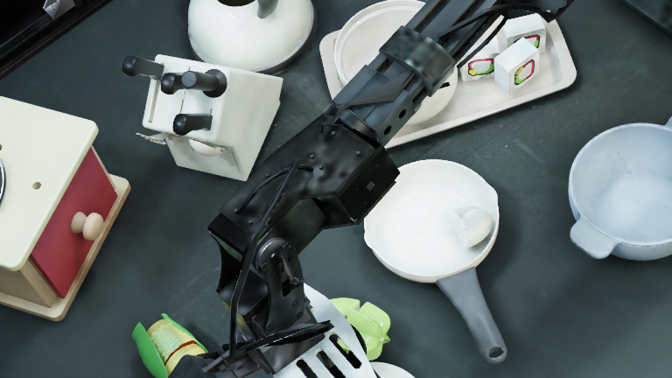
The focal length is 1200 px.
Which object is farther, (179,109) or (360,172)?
(179,109)

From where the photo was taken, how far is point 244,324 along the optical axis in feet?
2.641

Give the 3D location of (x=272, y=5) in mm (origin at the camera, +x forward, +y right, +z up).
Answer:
(1123, -59, 172)

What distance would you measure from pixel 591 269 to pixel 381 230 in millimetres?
186

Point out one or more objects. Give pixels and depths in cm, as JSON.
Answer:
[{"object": "black cylinder", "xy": [211, 87], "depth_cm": 100.2}, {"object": "knife", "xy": [170, 80], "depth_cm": 97.0}]

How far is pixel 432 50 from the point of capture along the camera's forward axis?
798 millimetres

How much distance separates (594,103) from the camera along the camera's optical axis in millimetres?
1113

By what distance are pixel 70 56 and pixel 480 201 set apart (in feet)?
1.501

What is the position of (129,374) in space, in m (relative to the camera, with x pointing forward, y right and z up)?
(1.034, -0.179, -0.160)

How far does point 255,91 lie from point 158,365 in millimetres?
262

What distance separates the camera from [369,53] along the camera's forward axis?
1166 mm

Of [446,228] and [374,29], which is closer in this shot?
[446,228]

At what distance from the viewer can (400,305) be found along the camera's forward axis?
3.389 feet

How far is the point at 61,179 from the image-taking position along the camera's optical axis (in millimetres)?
1014

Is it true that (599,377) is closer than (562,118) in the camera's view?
Yes

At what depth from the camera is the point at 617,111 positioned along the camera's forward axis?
1105mm

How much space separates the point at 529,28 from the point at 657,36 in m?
0.128

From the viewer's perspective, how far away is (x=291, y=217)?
0.771 m
